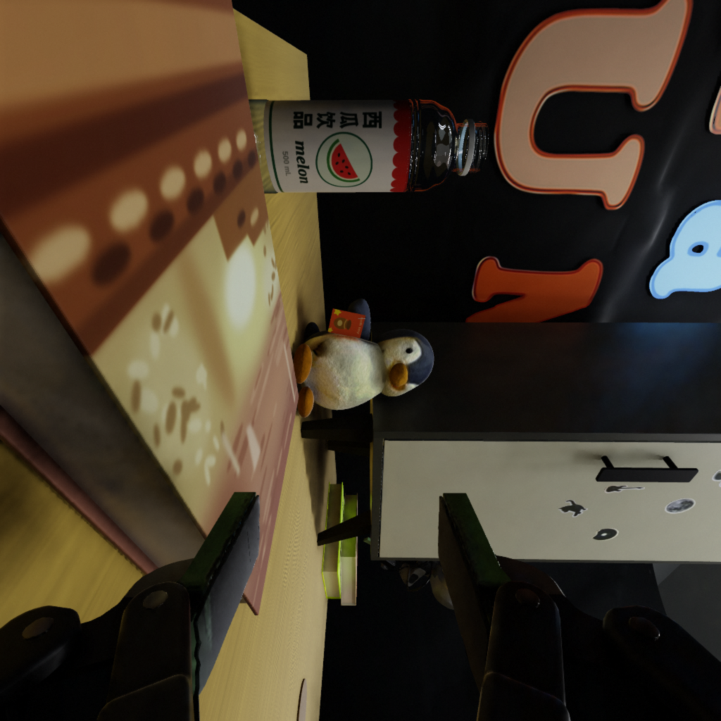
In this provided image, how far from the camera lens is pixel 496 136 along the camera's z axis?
2.398 ft

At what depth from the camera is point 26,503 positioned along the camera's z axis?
0.110 meters

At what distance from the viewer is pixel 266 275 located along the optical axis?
22.5 centimetres

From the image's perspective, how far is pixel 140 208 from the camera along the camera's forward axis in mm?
98

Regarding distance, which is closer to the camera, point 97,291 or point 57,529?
point 97,291

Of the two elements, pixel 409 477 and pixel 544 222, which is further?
pixel 544 222

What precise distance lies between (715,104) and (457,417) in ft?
2.536

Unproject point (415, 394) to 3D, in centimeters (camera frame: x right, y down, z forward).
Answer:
(9.2, 5.7, 61.4)

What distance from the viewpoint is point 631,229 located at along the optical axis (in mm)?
808

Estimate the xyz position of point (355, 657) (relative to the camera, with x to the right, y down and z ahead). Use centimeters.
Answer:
(-1.9, 108.9, 135.0)

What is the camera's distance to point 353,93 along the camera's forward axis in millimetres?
749

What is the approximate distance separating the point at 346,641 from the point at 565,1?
187.6 centimetres

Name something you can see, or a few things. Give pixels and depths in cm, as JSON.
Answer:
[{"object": "clear plastic bottle", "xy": [331, 163], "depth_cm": 28.1}]

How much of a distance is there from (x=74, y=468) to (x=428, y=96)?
85.4cm

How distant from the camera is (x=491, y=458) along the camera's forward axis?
58.1cm

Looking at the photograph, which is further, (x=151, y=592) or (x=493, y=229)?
(x=493, y=229)

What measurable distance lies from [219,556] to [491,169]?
0.864 metres

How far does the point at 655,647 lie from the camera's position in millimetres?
63
